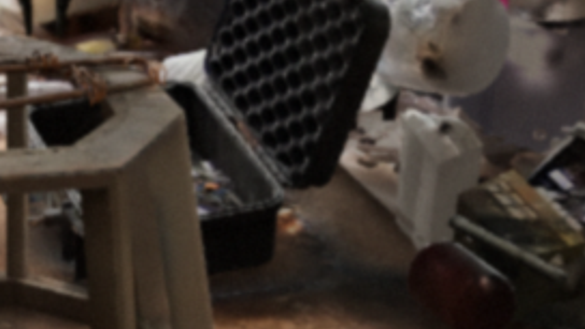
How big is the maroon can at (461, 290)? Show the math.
Actual size ≈ 14.5 cm
Opposite edges: (415, 254), (507, 326)
Size in the image = sqrt((507 - 415)^2 + (326 - 254)^2) = 117 px
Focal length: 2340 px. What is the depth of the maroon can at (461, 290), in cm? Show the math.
Depth = focal length * actual size / size in the image = 2340 * 14.5 / 117 = 290.0 cm
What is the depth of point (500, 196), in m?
3.018
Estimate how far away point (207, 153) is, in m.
3.221
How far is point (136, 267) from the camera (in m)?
2.802
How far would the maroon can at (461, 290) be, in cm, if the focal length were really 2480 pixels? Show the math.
Depth = focal length * actual size / size in the image = 2480 * 14.5 / 117 = 307.4 cm
